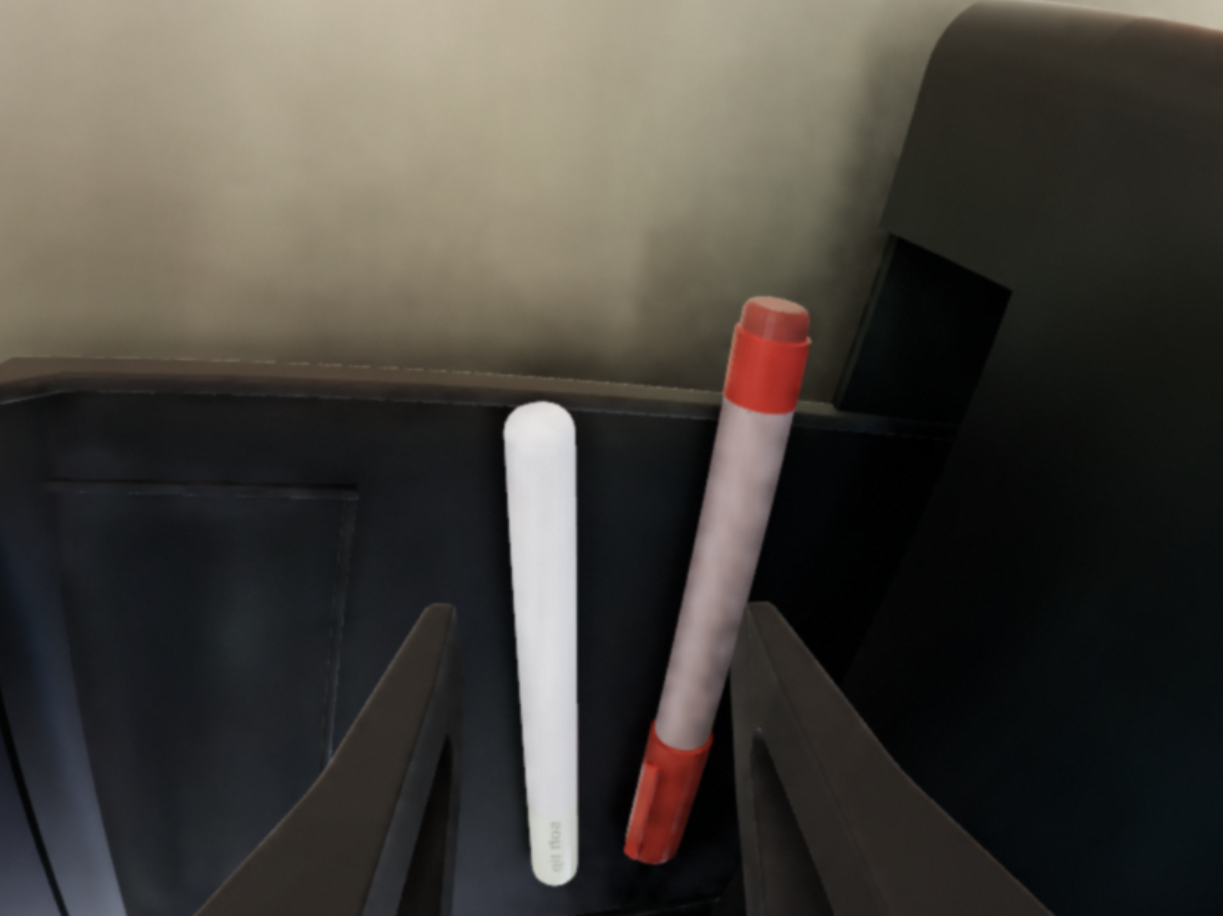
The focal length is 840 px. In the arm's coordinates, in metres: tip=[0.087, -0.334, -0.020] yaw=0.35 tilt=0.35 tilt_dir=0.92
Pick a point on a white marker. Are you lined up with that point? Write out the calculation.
White marker: pixel (553, 674)
Going straight down, the gripper lands at: (511, 467)
Gap right in the picture ≈ 0.005 m
Gap up in the picture ≈ -0.044 m
Picture right, in the arm's axes = (cos(yaw), sin(yaw)) = (cos(0.35), sin(0.35)) = (0.939, 0.343)
Picture up, in the arm's axes = (-sin(yaw), cos(yaw)) = (-0.343, 0.939)
Move = gap right × picture right + gap up × picture up = 0.005 × (0.939, 0.343) + (-0.044) × (-0.343, 0.939) = (0.020, -0.040) m
New position = tip + move = (0.087, -0.334) + (0.020, -0.040) = (0.107, -0.374) m
Distance to move = √(0.020² + (-0.040)²) = 0.045 m
Lined up (within 0.02 m)? 0.045 ≥ 0.02, so no
